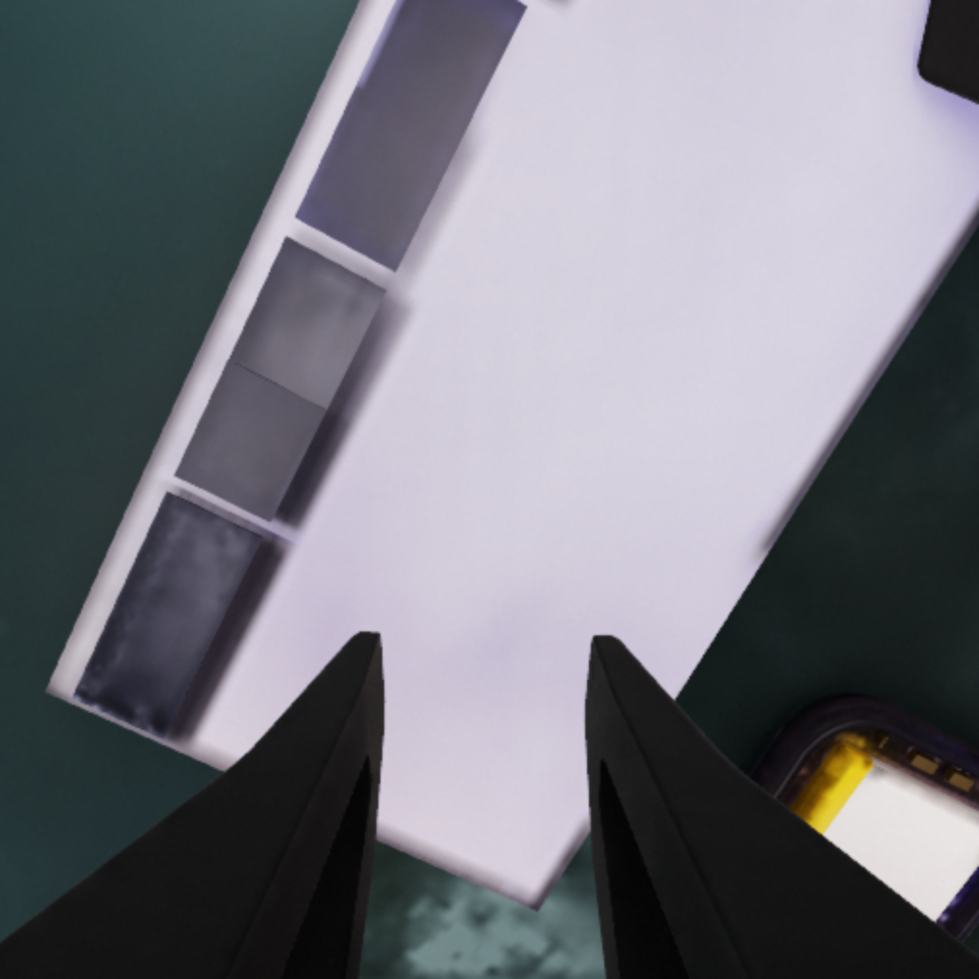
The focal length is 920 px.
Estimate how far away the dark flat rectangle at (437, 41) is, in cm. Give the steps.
True span ≈ 1.6 cm
Endpoints: (388, 17), (496, 70)
Span in pixels = sqrt((496 - 388)^2 + (70 - 17)^2) = 120 px
Depth = focal length * true span / span in pixels = 920 * 1.6 / 120 = 12.3 cm
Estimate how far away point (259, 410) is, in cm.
14.0
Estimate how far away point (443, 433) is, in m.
0.143
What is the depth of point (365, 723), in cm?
9.8
